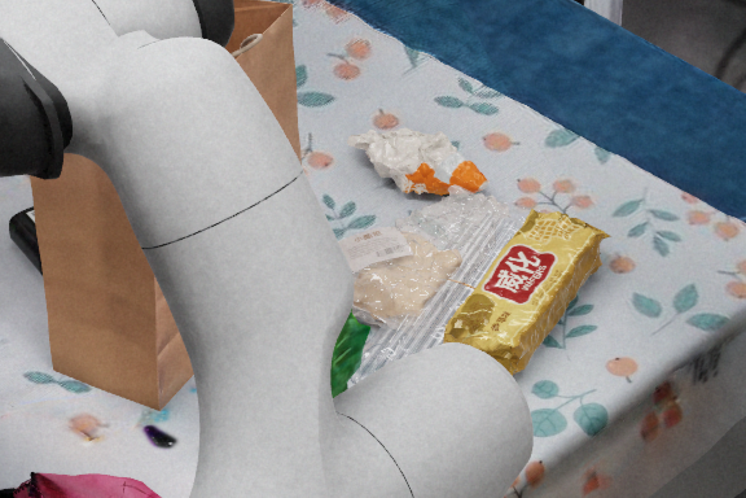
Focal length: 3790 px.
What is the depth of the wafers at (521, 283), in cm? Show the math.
True size ≈ 7.0 cm
Opposite edges: (492, 262), (563, 315)
Size in pixels = √((563 − 492)² + (315 − 262)²) = 89 px
Distance from the camera = focal length × true size ÷ size in pixels = 3790 × 7.0 ÷ 89 = 298.1 cm
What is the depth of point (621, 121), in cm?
320.3
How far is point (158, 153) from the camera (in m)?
2.26
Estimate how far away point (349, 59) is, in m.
3.28
